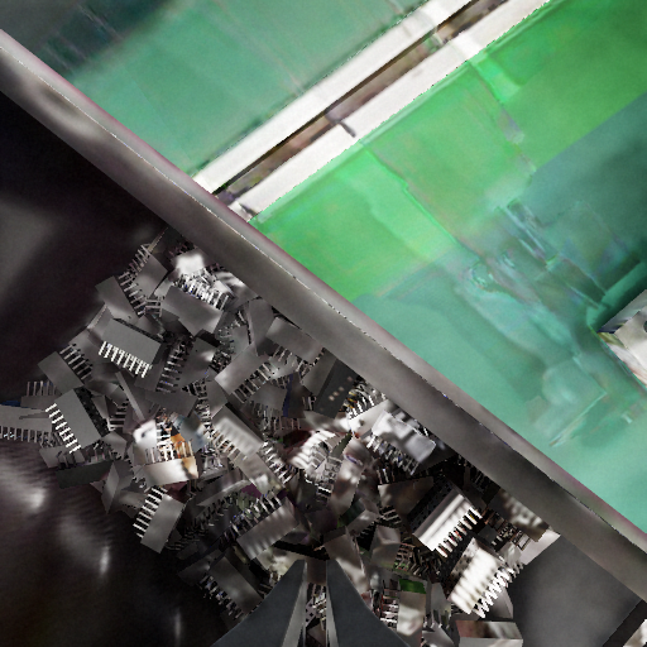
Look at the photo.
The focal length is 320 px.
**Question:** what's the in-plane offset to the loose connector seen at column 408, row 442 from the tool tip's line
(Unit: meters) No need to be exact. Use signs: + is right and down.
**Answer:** (0.03, -0.03)

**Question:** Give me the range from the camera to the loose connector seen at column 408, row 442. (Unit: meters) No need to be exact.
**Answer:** 0.11

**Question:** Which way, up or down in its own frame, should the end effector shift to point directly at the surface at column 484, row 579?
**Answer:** down

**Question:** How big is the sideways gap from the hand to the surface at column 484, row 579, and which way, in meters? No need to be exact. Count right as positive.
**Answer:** 0.06

